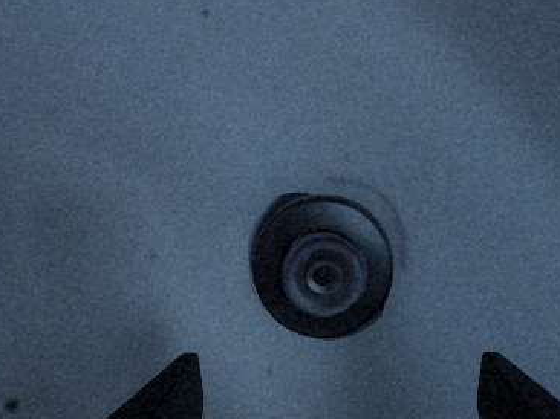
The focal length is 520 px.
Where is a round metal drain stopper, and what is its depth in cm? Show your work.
Position in the image: (326, 292)
Edge pixels: (323, 194), (323, 337)
Size in the image = 337 - 194 = 143 px
Real size ~ 4.8 cm
Depth = focal length * real size / size in the image = 520 * 4.8 / 143 = 17.5 cm
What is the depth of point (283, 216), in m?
0.176
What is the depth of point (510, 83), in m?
0.145
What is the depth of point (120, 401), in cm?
16.6
